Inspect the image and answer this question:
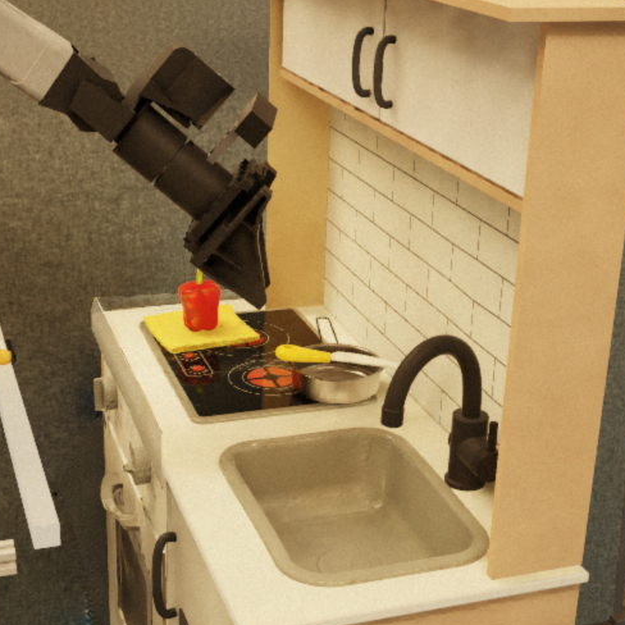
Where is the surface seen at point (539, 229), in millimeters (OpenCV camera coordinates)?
(157, -57, 826)

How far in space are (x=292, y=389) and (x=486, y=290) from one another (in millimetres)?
265

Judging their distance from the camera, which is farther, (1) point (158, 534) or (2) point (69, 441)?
(2) point (69, 441)

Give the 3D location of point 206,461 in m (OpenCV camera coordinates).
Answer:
(-0.096, 0.135, 1.088)

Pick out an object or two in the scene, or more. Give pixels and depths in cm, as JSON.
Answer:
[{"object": "knob", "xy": [142, 474], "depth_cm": 118.3}, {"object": "red bell pepper", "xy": [195, 306], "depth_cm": 133.5}, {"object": "black tap", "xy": [484, 461], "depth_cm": 100.9}, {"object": "knife", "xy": [290, 355], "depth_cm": 121.3}]

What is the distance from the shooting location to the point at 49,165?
1509 mm

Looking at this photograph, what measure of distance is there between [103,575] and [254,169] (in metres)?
0.798

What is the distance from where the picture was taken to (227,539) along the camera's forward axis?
0.965 metres

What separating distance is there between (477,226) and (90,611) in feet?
3.071

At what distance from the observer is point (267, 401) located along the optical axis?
1.202m

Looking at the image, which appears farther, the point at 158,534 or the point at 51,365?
the point at 51,365

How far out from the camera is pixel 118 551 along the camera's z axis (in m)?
1.435

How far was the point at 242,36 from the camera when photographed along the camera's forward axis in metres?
1.543

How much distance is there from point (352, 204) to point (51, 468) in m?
0.586

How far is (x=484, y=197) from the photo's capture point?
1043 millimetres

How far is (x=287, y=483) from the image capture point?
3.733ft

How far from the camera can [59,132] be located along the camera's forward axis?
150.2 cm

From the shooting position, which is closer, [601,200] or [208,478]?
[601,200]
